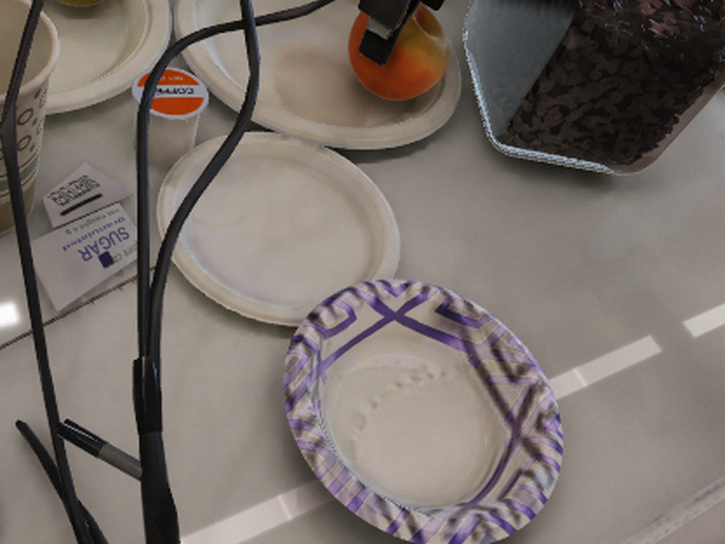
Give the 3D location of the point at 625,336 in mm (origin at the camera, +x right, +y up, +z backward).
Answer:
(175, -43, -503)

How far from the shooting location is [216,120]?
50.5 centimetres

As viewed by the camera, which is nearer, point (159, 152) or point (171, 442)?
point (171, 442)

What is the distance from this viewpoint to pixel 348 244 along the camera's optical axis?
47.5cm

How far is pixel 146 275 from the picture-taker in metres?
0.274

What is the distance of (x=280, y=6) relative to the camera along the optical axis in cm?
59.5

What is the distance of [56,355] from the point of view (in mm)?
374

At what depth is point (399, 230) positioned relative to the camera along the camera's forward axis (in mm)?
497

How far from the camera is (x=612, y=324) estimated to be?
50.6 cm

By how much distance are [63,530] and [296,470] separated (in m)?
0.112

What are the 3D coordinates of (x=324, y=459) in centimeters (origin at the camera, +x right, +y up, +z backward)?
(-1.8, -8.8, -34.9)

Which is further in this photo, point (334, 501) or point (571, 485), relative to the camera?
point (571, 485)

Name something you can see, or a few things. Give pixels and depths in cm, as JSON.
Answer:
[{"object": "purple patterned paper plate", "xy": [386, 362], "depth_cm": 43.1}, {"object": "sugar packets", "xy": [58, 252], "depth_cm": 40.2}, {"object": "small white packet", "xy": [86, 183], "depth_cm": 43.4}]

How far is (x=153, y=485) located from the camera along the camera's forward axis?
24.6cm

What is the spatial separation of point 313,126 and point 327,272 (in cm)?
10.7

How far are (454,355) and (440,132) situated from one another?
203 mm

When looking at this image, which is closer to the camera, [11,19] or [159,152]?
[11,19]

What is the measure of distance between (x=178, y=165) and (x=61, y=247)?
88 millimetres
